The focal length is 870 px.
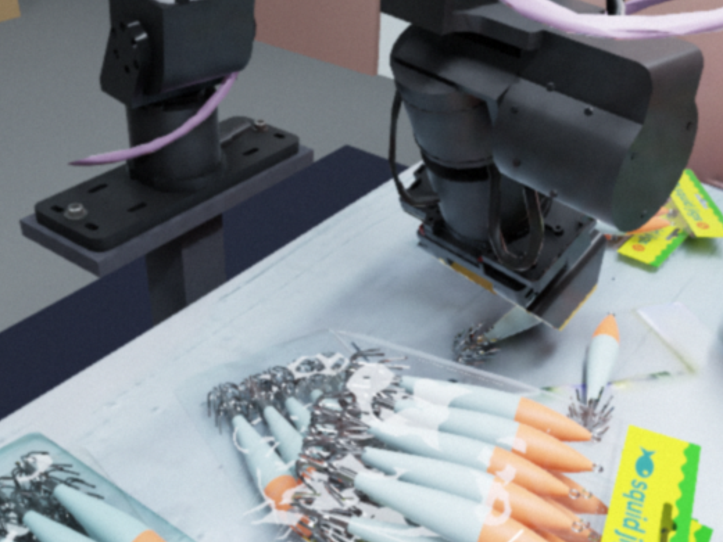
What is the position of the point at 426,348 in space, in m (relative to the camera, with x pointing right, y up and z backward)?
(0.038, -0.045, -0.511)

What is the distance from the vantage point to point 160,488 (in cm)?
41.5

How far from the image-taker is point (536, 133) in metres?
0.337

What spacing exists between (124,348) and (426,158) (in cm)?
21.0

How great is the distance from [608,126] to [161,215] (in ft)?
1.120

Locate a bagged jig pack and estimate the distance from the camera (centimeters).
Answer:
(598, 502), 32.7 centimeters

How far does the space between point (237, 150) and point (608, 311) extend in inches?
11.51

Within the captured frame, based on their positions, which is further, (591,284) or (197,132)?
(197,132)

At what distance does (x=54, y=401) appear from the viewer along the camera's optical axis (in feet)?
1.517

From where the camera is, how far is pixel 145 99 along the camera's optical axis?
1.826 feet

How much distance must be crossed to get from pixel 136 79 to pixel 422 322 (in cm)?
23.0

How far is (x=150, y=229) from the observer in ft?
1.882

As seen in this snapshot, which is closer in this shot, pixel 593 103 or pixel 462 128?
pixel 593 103

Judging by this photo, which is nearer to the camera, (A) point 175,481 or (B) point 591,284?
(A) point 175,481

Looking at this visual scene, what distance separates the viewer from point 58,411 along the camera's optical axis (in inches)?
17.97

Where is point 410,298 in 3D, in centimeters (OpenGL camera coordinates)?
(3.1, -1.8, -55.2)

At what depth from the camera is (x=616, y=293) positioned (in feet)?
1.856

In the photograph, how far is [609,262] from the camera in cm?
59.6
